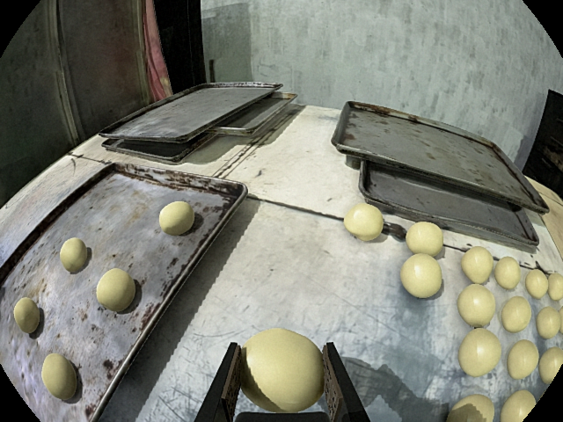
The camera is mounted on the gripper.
Input: Depth reading at the raw dough ball at (282, 375)? Answer in a sentence.
Output: The depth of the raw dough ball at (282, 375) is 95 mm.
Input: Distance of the raw dough ball at (282, 375) relative to the surface at (75, 105)? Answer in a sentence.
Output: The distance separating the surface at (75, 105) and the raw dough ball at (282, 375) is roughly 1261 mm.
Input: Along the viewing direction, how far away is the surface at (275, 199)? Answer in a sentence.
Output: Along the camera's viewing axis, the surface at (275, 199) is 382 mm out.
Input: how far is it the surface at (204, 274) to the surface at (310, 125)
Answer in a sentence.
Output: The surface at (204, 274) and the surface at (310, 125) are 564 mm apart.
Input: Measure the straight-line distance from the surface at (243, 254) to the surface at (131, 195). Answer in a sentence.
Output: From the surface at (243, 254) to the surface at (131, 195) it is 301 mm.
Input: Is the surface at (131, 195) more in the foreground than the surface at (243, 254)?
Output: No.
Input: Could you work out the distance between the surface at (43, 151) and the surface at (275, 199)? Answer in a sentence.
Output: Measured in 3D, the distance from the surface at (43, 151) to the surface at (275, 199) is 1092 mm.
Input: I'd like the distance from the camera to the surface at (75, 105). Answer in a sentence.
Output: The surface at (75, 105) appears at a camera distance of 629 mm.
